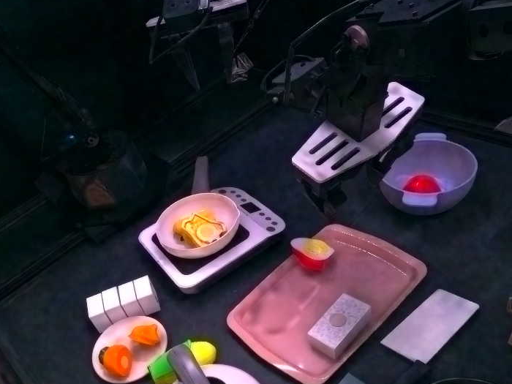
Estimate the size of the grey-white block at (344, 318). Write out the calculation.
Actual span ≈ 7.5 cm
Endpoints: (318, 350), (360, 300)
Span in the image = √((360 - 318)² + (350 - 300)²) = 65 px
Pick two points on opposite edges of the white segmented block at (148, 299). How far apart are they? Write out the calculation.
Actual span ≈ 5.1 cm
Endpoints: (140, 278), (153, 312)
Span in the image = √((153 - 140)² + (312 - 278)²) = 36 px
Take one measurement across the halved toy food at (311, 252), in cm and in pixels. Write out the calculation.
Actual span ≈ 5.4 cm
Endpoints: (290, 242), (328, 261)
Span in the image = √((328 - 290)² + (261 - 242)²) = 42 px
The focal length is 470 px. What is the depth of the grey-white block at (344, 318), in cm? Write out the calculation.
Depth = focal length · actual span / span in the image = 470 · 7.5 / 65 = 54.2 cm
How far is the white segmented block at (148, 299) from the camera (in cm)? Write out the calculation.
Depth = focal length · actual span / span in the image = 470 · 5.1 / 36 = 66.6 cm
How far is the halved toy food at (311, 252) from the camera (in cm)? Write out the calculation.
Depth = focal length · actual span / span in the image = 470 · 5.4 / 42 = 60.4 cm
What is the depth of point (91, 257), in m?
0.76
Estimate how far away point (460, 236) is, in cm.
59.8
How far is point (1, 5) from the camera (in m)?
0.82
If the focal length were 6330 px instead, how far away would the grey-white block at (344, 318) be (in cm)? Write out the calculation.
Depth = focal length · actual span / span in the image = 6330 · 7.5 / 65 = 730.4 cm
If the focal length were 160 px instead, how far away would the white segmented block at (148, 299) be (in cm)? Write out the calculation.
Depth = focal length · actual span / span in the image = 160 · 5.1 / 36 = 22.7 cm
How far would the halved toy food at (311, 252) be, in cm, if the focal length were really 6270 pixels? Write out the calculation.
Depth = focal length · actual span / span in the image = 6270 · 5.4 / 42 = 806.1 cm
